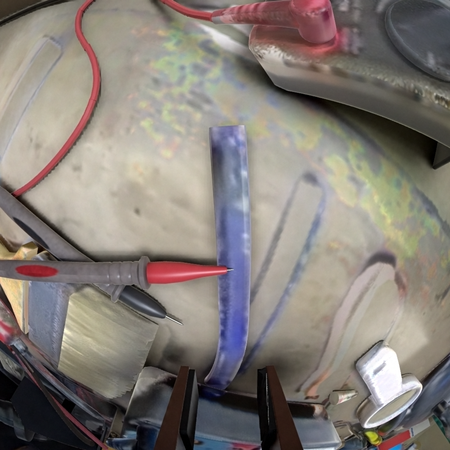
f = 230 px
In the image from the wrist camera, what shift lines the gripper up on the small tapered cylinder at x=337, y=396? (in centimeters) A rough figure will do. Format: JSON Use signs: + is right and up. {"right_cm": 9, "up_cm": -6}
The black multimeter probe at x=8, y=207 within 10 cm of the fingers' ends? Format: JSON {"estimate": false}
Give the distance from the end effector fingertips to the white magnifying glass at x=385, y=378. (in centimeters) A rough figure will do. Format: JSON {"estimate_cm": 12}
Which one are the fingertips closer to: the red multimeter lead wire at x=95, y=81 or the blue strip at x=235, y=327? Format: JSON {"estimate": "blue strip"}
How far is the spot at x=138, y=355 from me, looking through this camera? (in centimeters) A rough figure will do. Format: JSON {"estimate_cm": 10}
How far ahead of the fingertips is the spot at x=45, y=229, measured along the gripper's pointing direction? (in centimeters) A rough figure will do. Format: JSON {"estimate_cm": 1}
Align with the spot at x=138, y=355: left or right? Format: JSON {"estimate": "left"}
